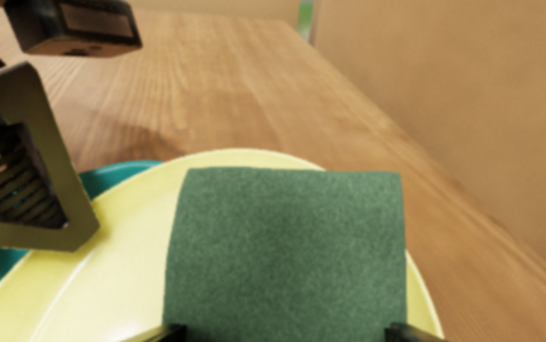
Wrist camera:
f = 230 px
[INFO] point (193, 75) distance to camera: 32.9 cm.
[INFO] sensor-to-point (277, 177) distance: 6.5 cm.
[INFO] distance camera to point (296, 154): 22.9 cm.
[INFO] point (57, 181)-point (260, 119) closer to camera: Point (57, 181).
